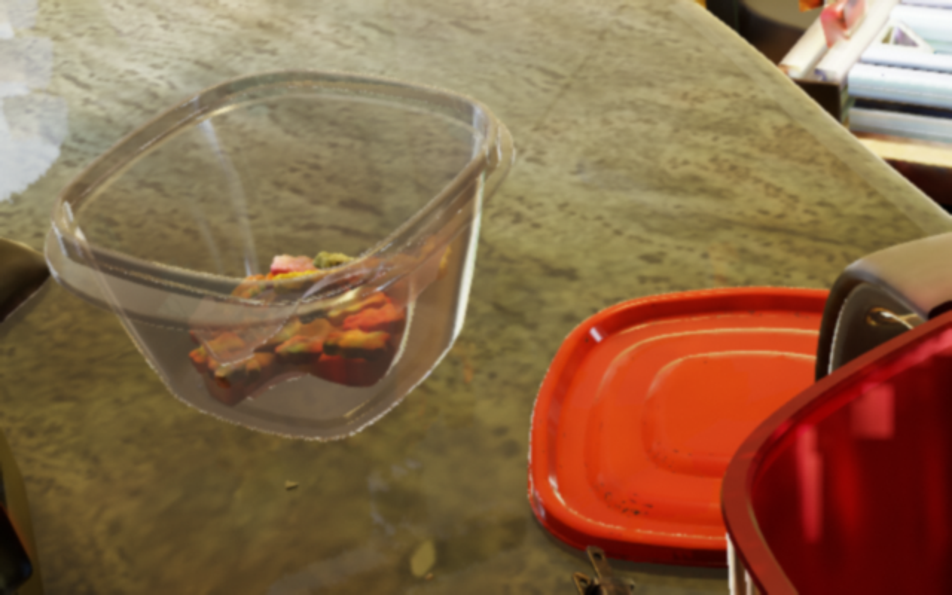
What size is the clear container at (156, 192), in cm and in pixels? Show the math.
Actual size ≈ 15.9 cm
Opposite edges: (77, 174), (468, 296)
Size in the image = sqrt((468 - 77)^2 + (296 - 174)^2) = 410 px
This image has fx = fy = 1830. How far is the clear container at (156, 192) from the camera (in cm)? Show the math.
Distance = focal length * actual size / size in the image = 1830 * 15.9 / 410 = 71.0 cm
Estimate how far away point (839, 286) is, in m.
0.35
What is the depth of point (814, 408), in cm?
28.4
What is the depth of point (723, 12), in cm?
115.2
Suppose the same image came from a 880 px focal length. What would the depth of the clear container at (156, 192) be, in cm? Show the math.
Distance = focal length * actual size / size in the image = 880 * 15.9 / 410 = 34.1 cm
